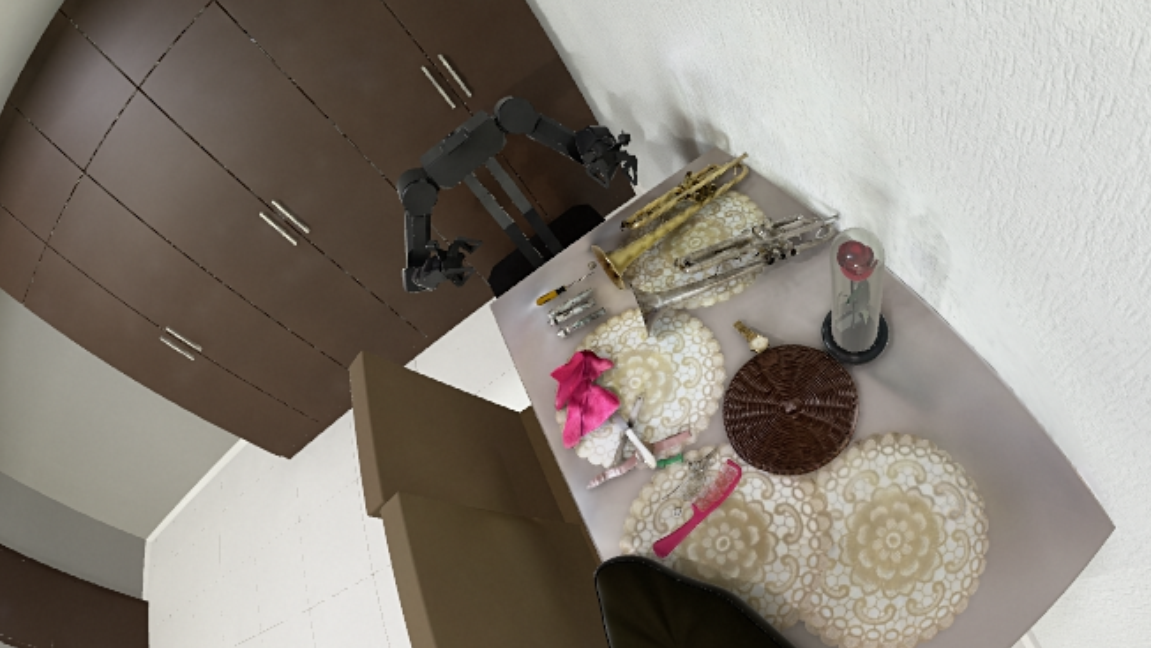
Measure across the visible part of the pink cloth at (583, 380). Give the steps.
True size: about 17.0 cm
Edge pixels: (579, 351), (592, 430)
Size in pixels = sqrt((592 - 579)^2 + (430 - 351)^2) = 80 px
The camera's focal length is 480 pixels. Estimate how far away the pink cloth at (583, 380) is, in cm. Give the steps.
Depth = focal length * true size / size in pixels = 480 * 17.0 / 80 = 102.0 cm
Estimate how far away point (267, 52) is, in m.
1.30
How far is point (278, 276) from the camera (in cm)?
193.4
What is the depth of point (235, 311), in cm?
194.5
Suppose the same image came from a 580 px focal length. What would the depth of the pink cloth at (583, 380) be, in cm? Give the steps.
Depth = focal length * true size / size in pixels = 580 * 17.0 / 80 = 123.2 cm
